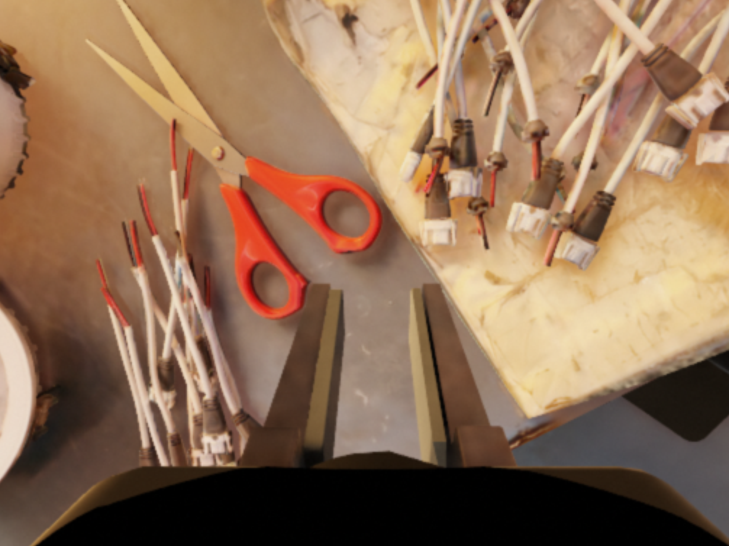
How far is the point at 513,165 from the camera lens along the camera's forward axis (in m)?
0.18

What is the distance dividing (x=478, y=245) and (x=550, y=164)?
0.154 feet

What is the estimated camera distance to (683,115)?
0.15 metres

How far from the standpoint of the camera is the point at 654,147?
0.16 metres

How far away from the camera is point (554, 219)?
0.547 ft

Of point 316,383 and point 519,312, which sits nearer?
point 316,383

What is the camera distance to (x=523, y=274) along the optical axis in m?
0.19

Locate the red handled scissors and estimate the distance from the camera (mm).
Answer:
(255,241), 212 mm

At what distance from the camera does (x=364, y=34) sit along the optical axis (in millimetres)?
183

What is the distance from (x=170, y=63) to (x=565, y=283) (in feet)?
0.73

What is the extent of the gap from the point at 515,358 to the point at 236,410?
0.15 meters

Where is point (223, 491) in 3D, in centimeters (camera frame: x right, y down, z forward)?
(-0.6, 0.9, 1.7)

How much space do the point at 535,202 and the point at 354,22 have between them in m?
0.11

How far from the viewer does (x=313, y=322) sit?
0.09 m

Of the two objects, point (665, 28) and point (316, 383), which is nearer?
point (316, 383)

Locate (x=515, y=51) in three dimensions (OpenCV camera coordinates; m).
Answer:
(0.058, -0.085, 0.152)

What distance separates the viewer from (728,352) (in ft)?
1.72

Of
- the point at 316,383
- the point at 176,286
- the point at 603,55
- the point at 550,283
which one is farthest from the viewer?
the point at 176,286

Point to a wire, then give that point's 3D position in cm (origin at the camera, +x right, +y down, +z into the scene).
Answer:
(454, 57), at (3.6, -8.7, 16.0)
